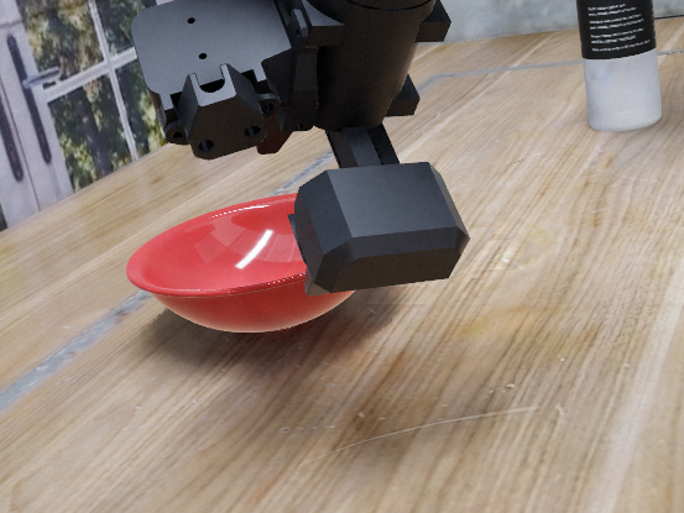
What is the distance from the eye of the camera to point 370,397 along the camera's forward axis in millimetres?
521

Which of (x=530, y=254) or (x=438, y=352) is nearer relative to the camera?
(x=438, y=352)

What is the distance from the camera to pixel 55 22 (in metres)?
1.05

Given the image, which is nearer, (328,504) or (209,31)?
(209,31)

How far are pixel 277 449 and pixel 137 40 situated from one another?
0.657ft

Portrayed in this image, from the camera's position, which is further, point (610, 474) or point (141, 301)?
point (141, 301)

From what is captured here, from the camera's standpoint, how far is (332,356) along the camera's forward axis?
57.4 centimetres

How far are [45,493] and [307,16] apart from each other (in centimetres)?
26.0

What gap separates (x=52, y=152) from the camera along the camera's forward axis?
1038 millimetres

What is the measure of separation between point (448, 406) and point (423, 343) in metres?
0.07

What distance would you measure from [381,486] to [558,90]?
2.351ft

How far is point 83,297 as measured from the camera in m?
0.74

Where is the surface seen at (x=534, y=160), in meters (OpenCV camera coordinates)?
(0.158, -0.079, 0.858)

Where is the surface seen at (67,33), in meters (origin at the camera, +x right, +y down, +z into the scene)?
(-0.281, -0.228, 1.065)

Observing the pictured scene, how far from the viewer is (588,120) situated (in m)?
0.94

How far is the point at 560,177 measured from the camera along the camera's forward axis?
2.629 feet

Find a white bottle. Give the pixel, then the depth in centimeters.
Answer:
(605, 42), 86.2 centimeters

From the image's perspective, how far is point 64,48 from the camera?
1060 mm
